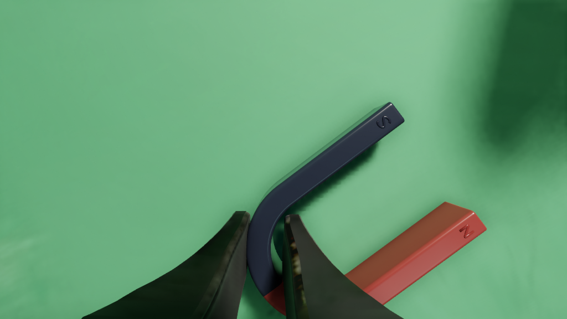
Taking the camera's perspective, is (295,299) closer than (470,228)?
Yes

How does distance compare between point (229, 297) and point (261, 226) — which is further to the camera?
point (261, 226)

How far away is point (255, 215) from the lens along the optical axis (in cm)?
10.8

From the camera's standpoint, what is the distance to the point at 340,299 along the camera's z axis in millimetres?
65

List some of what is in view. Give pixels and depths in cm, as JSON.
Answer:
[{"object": "magnet", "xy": [267, 215], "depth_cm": 10.8}]

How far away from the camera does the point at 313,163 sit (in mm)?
107

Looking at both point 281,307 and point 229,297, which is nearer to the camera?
point 229,297

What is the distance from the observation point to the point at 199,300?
0.204ft

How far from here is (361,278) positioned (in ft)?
0.386

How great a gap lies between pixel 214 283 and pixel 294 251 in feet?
0.086

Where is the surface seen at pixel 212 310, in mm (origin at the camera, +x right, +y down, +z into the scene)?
(-15, 31, 62)

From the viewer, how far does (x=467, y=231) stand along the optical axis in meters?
0.108

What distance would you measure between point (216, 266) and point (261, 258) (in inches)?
1.29

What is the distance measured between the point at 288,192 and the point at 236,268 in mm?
31

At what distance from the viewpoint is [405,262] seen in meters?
0.109

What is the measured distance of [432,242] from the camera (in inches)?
4.27

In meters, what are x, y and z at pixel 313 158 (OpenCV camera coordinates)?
(0.011, -0.001, 0.110)
